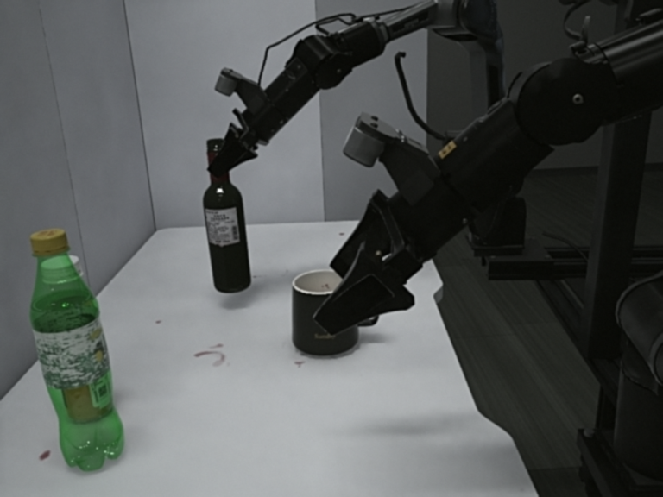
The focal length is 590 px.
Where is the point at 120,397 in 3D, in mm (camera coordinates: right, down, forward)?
(-258, 182, 723)

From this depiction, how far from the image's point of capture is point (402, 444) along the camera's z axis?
0.617 m

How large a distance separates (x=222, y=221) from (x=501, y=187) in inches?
21.24

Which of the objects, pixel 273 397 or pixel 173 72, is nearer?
pixel 273 397

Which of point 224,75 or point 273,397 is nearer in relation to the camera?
point 273,397

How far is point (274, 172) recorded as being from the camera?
1.354 metres

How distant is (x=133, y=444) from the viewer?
63.5 centimetres

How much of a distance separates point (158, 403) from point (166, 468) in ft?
0.404

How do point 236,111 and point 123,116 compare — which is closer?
point 236,111

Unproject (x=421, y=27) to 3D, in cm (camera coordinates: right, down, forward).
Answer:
(13.6, -33.4, 89.0)

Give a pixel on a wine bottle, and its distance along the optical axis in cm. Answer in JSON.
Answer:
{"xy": [226, 245], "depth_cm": 90.2}

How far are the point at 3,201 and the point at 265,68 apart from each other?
681 mm

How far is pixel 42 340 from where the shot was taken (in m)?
0.544

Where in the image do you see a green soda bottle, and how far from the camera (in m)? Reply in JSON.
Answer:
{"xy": [54, 292], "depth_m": 0.536}

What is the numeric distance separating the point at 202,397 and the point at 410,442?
0.259 meters

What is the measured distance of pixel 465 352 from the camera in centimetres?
225.2

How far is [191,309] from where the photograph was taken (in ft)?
3.134

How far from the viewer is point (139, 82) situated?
4.230 feet

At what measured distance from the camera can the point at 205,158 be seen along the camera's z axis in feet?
4.405
